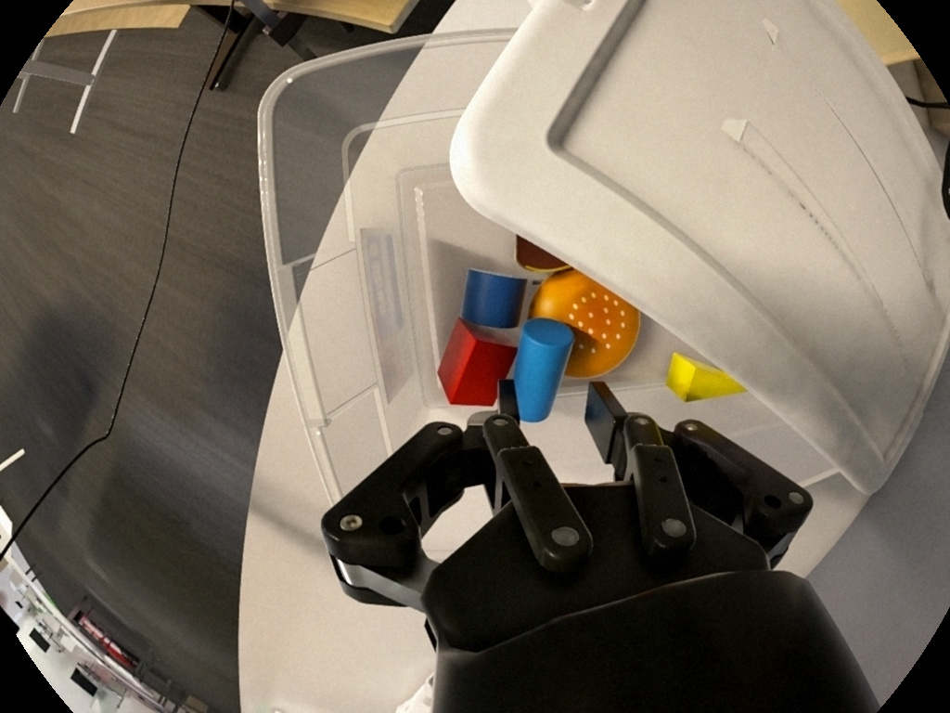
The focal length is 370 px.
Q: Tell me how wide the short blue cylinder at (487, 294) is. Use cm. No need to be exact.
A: 3 cm
